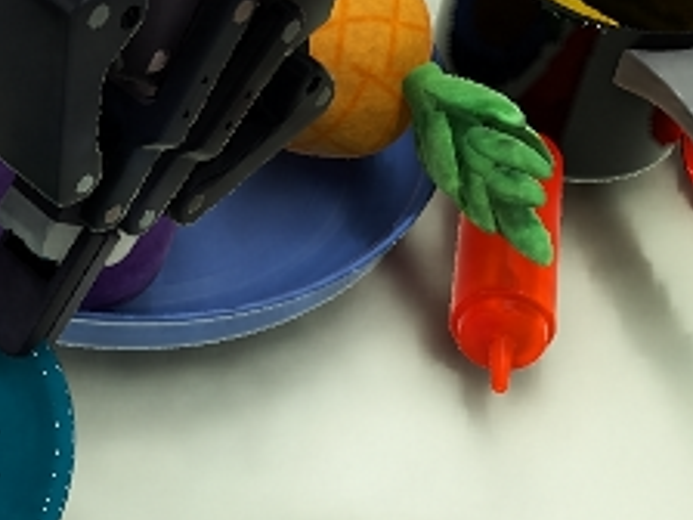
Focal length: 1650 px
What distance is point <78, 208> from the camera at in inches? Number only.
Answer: 15.0
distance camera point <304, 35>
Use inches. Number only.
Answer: 16.2
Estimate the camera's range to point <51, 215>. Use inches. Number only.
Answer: 14.8
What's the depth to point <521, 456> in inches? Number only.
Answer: 21.5
